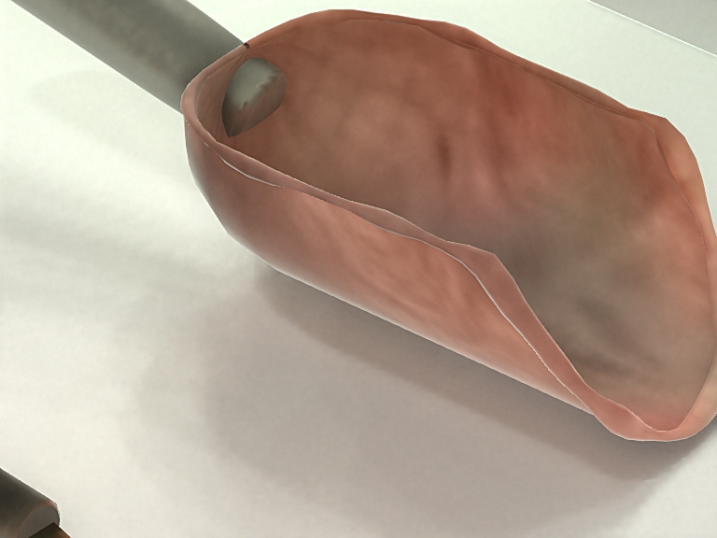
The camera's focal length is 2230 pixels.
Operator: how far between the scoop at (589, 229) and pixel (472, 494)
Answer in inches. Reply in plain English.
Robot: Looks like 3.2 inches.
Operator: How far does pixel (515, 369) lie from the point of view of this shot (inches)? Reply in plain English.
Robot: Maybe 17.3 inches.
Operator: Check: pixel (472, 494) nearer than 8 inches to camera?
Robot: No.
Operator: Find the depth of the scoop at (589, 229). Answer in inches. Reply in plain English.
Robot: The scoop at (589, 229) sits about 19.2 inches away.
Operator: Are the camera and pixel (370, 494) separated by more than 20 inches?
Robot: No.
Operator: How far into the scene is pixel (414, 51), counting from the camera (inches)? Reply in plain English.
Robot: Maybe 20.0 inches.
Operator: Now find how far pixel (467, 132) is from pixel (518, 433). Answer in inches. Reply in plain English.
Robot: It comes to 3.3 inches.
